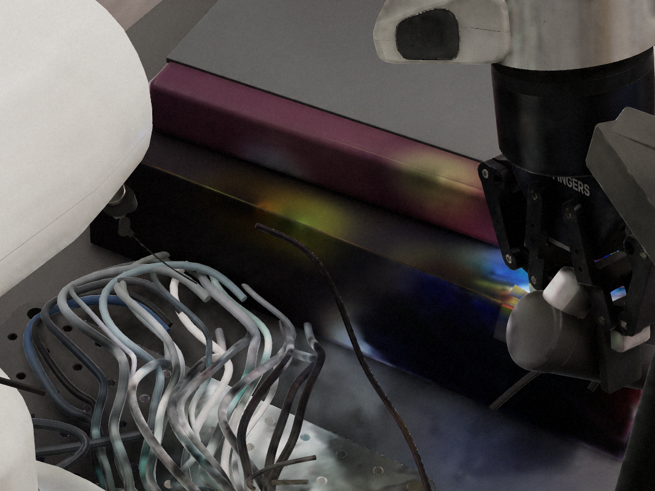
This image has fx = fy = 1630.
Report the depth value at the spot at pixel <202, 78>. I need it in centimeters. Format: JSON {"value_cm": 108.5}
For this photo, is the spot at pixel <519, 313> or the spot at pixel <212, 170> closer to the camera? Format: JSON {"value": "spot at pixel <519, 313>"}
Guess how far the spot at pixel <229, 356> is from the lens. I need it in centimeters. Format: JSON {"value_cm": 102.9}
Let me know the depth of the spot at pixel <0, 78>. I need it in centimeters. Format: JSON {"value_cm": 57.3}
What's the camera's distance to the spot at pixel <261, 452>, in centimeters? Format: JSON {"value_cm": 100.0}
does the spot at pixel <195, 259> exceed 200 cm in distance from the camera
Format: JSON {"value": false}
